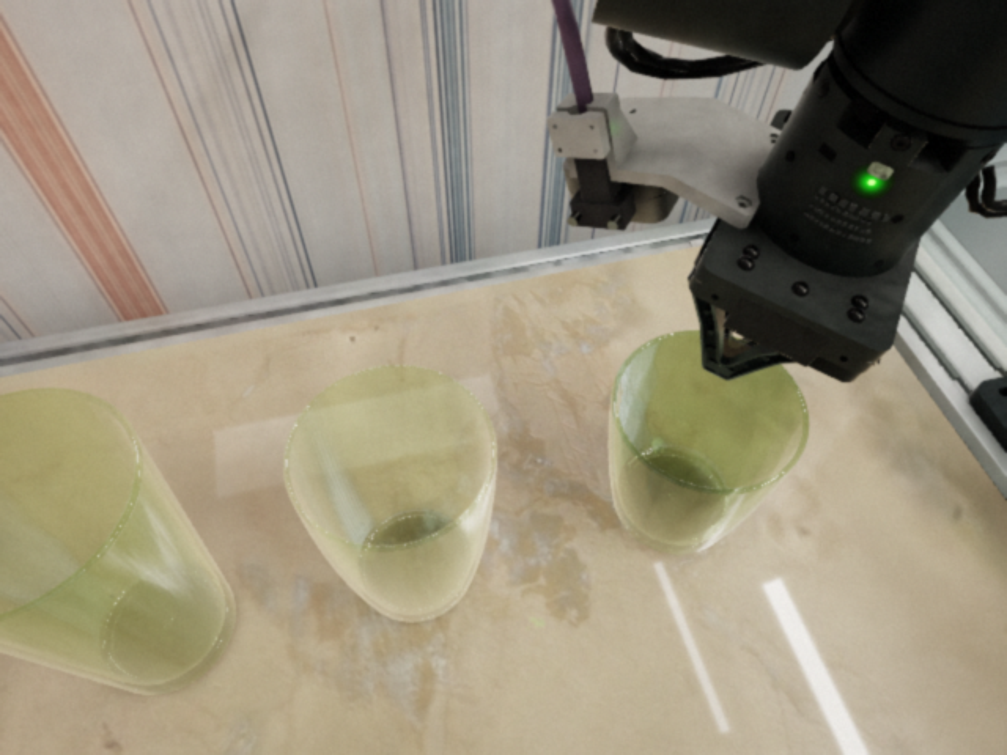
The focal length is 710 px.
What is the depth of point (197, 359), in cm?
42.3
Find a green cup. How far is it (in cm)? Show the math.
Location: (664, 491)
Opposite edges: (608, 411), (780, 483)
Size in the image = sqrt((780 - 608)**2 + (483 - 411)**2) = 186 px
Physical size ~ 7.3 cm
Distance = focal length * physical size / size in the image = 710 * 7.3 / 186 = 27.9 cm
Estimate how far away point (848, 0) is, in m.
0.17
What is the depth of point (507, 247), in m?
0.53
